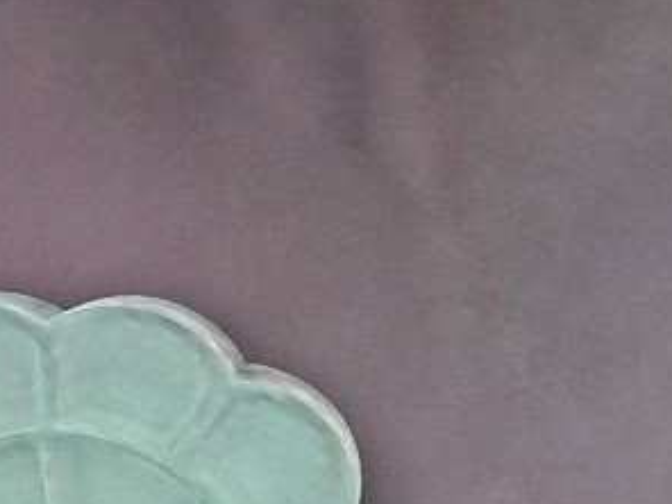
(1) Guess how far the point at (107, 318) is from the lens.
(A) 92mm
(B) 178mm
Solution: B
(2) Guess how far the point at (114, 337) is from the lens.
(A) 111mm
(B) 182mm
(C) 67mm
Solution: B
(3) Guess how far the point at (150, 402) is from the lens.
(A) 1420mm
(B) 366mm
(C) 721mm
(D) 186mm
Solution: D
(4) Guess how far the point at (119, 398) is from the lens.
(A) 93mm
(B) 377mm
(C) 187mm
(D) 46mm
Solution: C
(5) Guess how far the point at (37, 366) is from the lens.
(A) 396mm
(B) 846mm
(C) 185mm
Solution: C
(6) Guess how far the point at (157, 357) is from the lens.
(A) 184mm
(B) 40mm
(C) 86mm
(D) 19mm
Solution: A
